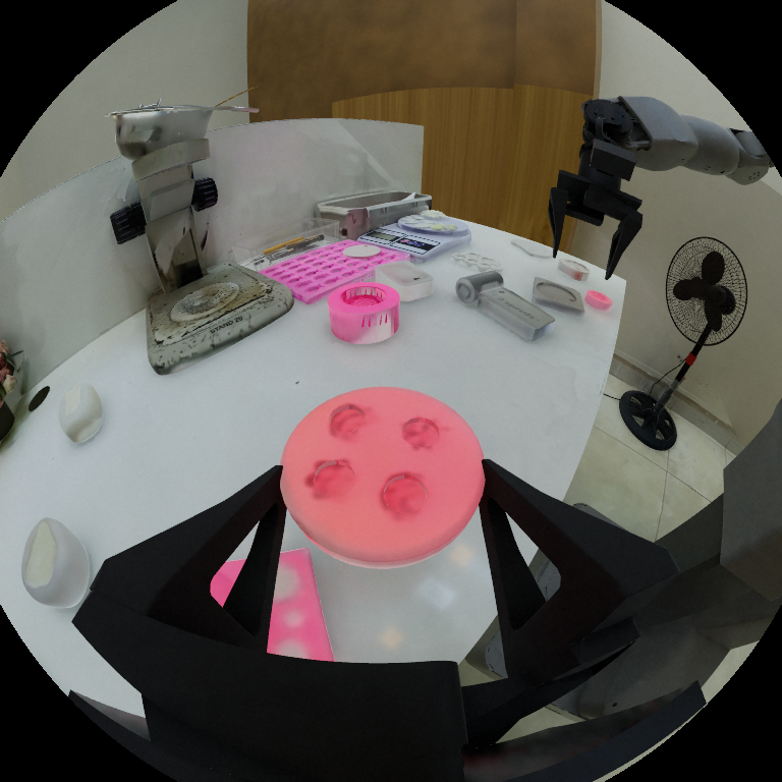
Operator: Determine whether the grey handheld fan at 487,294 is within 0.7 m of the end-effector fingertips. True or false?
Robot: True.
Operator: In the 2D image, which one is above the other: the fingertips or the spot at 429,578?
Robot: The fingertips.
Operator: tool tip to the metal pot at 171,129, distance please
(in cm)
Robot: Roughly 36.1 cm.
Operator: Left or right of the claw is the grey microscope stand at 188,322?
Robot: Left.
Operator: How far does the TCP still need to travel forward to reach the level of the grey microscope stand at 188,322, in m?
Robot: Roughly 0.233 m.
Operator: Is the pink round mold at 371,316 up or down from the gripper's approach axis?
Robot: Up.
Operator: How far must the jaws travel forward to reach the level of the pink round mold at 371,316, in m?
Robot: Roughly 0.198 m.
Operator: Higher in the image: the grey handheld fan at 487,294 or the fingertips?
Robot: The grey handheld fan at 487,294.
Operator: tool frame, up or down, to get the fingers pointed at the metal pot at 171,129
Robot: Up.
